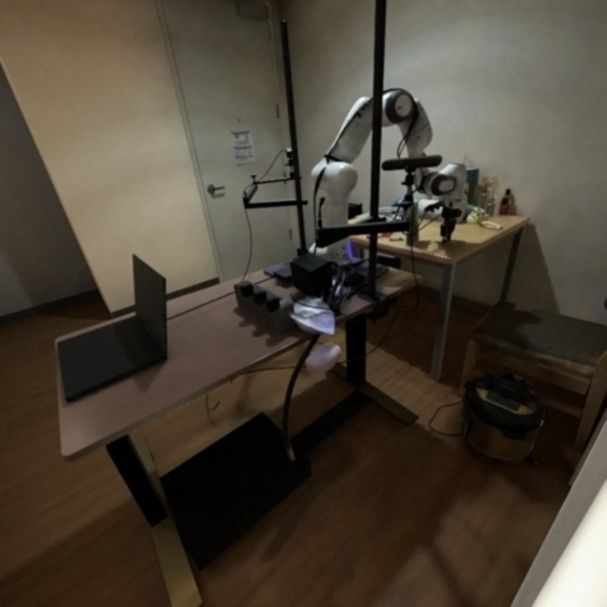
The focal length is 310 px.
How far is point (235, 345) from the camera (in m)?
0.898
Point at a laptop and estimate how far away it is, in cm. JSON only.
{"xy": [92, 359], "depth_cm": 86.8}
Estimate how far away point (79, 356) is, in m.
0.885
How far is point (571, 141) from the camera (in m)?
1.591
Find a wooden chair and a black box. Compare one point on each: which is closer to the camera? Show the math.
Wooden chair: at (568, 342), depth: about 131.6 cm
Black box: at (306, 281), depth: about 108.8 cm
Comparison: 108.8 < 131.6
Answer: black box
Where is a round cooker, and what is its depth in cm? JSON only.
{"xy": [495, 399], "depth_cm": 122.6}
